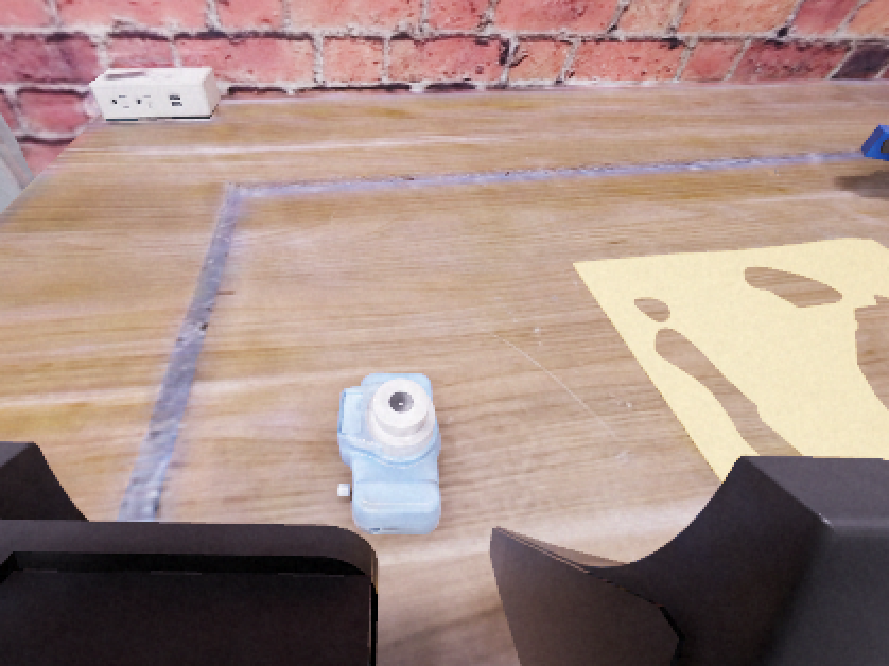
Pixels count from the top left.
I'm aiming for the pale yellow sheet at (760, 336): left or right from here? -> right
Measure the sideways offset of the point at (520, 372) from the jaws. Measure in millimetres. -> 89 mm right
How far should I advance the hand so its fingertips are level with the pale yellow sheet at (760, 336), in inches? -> 6.6 in
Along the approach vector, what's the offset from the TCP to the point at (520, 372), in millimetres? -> 136 mm
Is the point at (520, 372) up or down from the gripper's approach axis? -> down
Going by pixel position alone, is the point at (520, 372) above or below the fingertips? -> above
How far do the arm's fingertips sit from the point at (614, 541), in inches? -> 5.3 in
